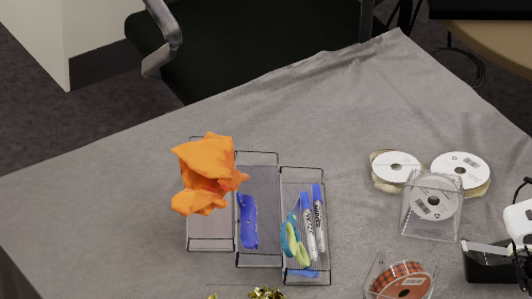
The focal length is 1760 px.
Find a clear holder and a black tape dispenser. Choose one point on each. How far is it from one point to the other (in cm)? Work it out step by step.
Clear holder: at (449, 229), depth ≈ 290.1 cm
Black tape dispenser: at (482, 266), depth ≈ 277.7 cm
Difference across the image ≈ 6.6 cm
Depth difference = 290.1 - 277.7 = 12.4 cm
Distance = sqrt(difference across the image^2 + depth difference^2) = sqrt(6.6^2 + 12.4^2) = 14.0 cm
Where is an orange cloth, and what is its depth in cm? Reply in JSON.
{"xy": [217, 176], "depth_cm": 281.0}
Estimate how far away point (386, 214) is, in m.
2.93
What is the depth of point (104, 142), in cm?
306.7
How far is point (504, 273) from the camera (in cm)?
279.0
